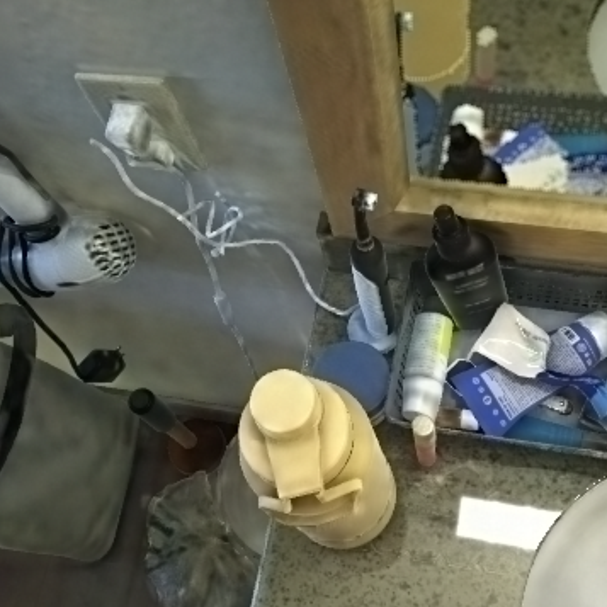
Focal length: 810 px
As the crow flies, the crumpled plastic bag at 181,538 to the spot at pixel 38,208 is 84.8 cm.
From where the picture was taken, the crumpled plastic bag at 181,538 is about 145.5 cm away.
Between the hair dryer at 36,247 and the spot at pixel 216,414, the one closer to the camera is the hair dryer at 36,247.
distance from the spot at pixel 124,255 to the hair dryer at 36,247 is roughly 8.8 cm
The spot at pixel 124,255 lies at roughly 82.2 cm from the camera.
Of the two, the spot at pixel 196,281 and the spot at pixel 38,208, the one nearest the camera is the spot at pixel 38,208.
The actual distance between the spot at pixel 216,414 and the spot at pixel 70,181 is close to 84.5 cm.
In camera coordinates, the spot at pixel 48,487 has a depth of 127.2 cm.
